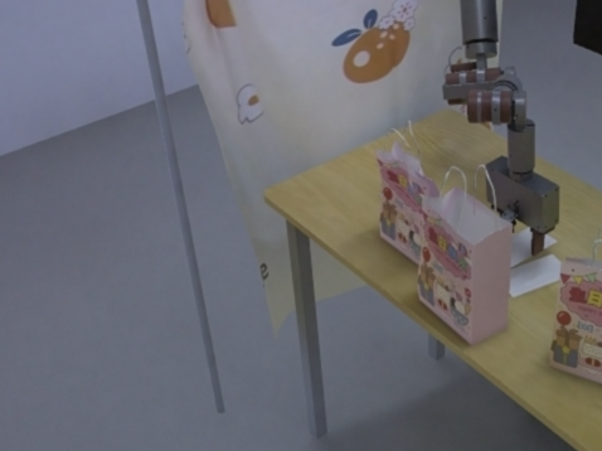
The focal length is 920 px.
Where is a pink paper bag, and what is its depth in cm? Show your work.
Pixel: (406, 198)
Endpoints: (405, 128), (412, 260)
Span in pixels = sqrt((412 - 405)^2 + (260 - 128)^2) = 132 px
Physical span: about 25.4 cm
Depth = focal length * physical span / span in pixels = 920 * 25.4 / 132 = 177.0 cm
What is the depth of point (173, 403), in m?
2.45
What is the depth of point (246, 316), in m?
2.73
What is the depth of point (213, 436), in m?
2.36
